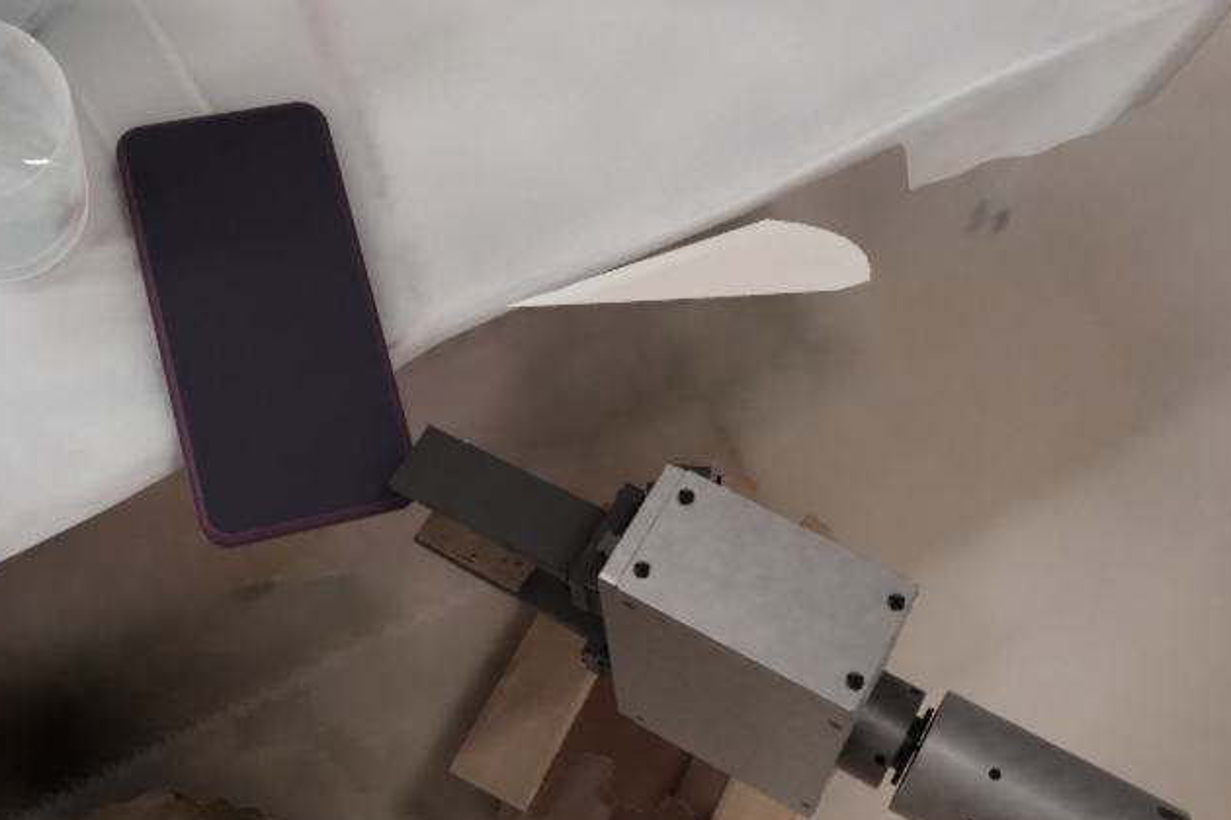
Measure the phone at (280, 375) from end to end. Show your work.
Real span: about 16.5 cm
Opposite edges: (221, 113), (315, 528)
Apparent span = sqrt((315 - 221)^2 + (528 - 113)^2) = 426 px
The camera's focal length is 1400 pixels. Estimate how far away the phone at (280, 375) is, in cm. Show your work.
Distance = focal length * real span / apparent span = 1400 * 16.5 / 426 = 54.2 cm
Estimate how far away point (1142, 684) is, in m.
1.111
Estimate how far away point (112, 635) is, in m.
0.957
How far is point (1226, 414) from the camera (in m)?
1.196
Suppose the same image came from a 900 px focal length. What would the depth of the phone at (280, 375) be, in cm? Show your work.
Distance = focal length * real span / apparent span = 900 * 16.5 / 426 = 34.9 cm
